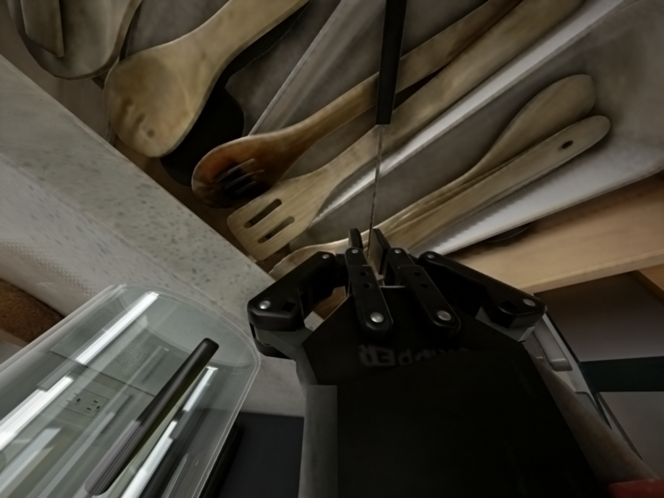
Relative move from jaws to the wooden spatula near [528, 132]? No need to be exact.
right 12 cm, up 8 cm, forward 2 cm
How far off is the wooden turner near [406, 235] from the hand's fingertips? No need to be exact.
5 cm
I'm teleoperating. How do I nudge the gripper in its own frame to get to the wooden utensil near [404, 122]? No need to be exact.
right 3 cm, up 9 cm, forward 3 cm
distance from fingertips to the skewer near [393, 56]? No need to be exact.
12 cm
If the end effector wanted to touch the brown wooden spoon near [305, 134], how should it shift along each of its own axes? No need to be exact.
left 5 cm, up 8 cm, forward 3 cm
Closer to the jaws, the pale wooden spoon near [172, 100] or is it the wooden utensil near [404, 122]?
the wooden utensil
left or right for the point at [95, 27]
left
